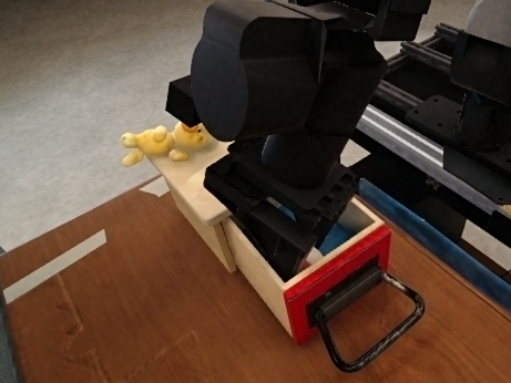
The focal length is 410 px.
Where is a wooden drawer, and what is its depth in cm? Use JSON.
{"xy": [322, 289], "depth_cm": 35.0}
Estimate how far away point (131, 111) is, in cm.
190.8
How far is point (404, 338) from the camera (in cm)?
38.6
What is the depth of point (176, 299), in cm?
43.5
